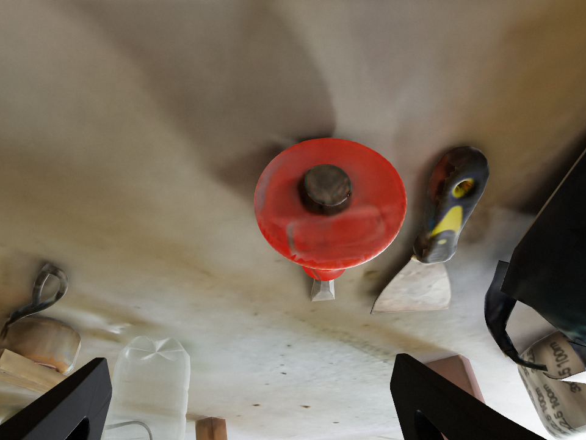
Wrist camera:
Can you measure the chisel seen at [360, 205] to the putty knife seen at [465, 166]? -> Approx. 3.0 inches.
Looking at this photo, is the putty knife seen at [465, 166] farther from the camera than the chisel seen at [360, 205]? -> Yep.
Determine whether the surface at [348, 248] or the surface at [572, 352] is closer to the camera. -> The surface at [348, 248].
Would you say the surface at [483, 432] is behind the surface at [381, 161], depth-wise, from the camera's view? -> Nope.
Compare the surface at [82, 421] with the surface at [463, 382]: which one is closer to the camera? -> The surface at [82, 421].
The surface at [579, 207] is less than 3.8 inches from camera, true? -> Nope.
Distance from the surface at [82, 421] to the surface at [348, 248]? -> Approx. 4.7 inches.
